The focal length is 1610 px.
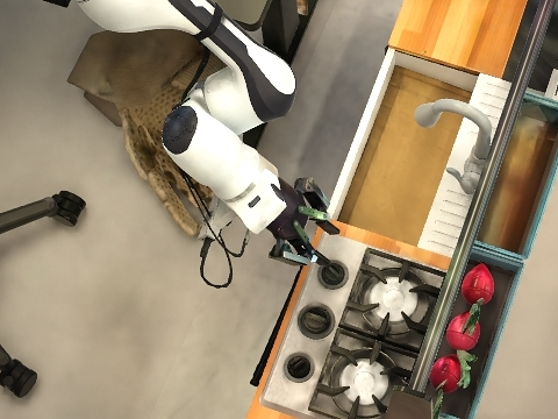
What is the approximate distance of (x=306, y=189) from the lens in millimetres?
2440

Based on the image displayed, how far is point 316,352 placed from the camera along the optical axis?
2.50 meters

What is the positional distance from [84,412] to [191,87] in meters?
0.96

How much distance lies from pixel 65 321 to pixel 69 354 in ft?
0.22

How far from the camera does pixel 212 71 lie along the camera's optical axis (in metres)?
3.18

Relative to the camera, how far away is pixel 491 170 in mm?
2067

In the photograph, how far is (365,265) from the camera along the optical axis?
2.52 metres

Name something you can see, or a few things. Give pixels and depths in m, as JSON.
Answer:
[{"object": "toy faucet", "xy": [428, 113], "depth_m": 2.465}, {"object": "toy radish", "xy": [483, 292], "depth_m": 2.370}, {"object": "tap lever", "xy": [469, 179], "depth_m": 2.536}, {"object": "stove knob", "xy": [314, 325], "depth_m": 2.498}]

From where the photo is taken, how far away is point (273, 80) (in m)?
2.29

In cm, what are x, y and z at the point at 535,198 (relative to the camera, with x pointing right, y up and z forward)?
(39.4, 1.7, 247.5)

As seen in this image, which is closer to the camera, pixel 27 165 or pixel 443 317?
pixel 443 317

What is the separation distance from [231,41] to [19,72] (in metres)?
1.18

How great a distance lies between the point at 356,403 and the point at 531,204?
40.7cm

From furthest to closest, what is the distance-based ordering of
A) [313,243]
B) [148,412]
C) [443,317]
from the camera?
[148,412] > [313,243] > [443,317]

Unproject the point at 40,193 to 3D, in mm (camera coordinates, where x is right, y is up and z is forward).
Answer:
(-479, 31, 3245)

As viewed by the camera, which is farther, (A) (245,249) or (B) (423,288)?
(A) (245,249)

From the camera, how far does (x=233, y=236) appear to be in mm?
3193

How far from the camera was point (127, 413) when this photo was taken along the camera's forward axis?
3080mm
